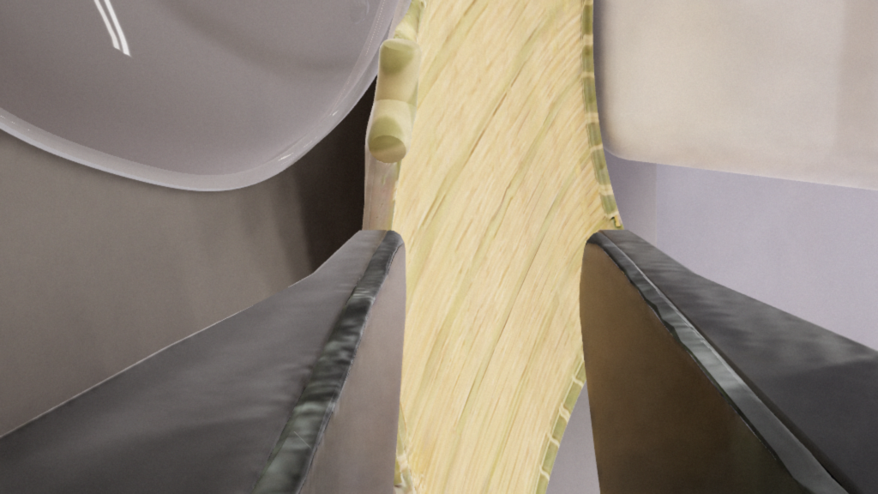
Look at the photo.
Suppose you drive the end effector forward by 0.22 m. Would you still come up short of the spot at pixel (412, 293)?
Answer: No.
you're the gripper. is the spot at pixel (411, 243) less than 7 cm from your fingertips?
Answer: No.
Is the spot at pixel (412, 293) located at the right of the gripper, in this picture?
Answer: No.
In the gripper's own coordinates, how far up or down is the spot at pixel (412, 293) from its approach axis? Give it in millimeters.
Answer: You'd move 25 mm down.
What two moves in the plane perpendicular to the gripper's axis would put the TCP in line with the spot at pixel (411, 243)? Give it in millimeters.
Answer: You'd move 13 mm left and 13 mm down.
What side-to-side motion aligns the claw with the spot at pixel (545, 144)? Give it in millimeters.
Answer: It's 32 mm right.
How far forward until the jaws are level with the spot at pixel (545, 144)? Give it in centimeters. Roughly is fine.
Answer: Around 23 cm to go.
